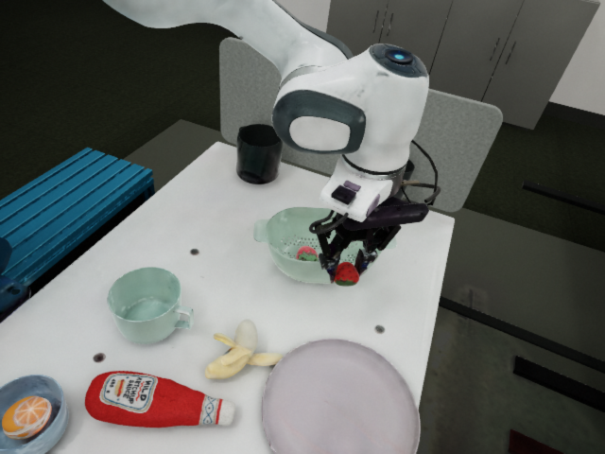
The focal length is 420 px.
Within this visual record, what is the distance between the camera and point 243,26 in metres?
0.520

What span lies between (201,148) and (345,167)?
6.362ft

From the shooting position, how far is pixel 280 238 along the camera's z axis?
0.979 meters

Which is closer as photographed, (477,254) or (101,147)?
(477,254)

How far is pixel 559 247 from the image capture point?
204.6cm

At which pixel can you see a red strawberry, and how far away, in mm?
(351, 275), 714 mm

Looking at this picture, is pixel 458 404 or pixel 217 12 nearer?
pixel 217 12

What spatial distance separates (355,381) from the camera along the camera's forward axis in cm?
76.3

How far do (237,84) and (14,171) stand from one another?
57.44 inches

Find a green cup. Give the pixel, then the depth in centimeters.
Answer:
(137,311), 82.1 centimeters

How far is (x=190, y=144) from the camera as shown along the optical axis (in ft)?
7.739

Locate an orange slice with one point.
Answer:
(40, 409)

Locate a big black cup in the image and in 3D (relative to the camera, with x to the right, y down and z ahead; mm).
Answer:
(250, 149), at (-136, -203, 1101)

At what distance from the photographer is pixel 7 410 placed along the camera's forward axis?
654 mm

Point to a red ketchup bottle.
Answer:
(132, 390)

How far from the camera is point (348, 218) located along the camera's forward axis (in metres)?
0.541

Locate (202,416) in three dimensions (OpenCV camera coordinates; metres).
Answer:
(-0.157, 0.299, 0.657)

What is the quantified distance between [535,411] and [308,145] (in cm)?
137.7

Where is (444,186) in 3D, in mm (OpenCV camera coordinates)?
(388, -110, 1139)

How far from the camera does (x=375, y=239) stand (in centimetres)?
69.6

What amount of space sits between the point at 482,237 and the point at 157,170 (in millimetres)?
1661
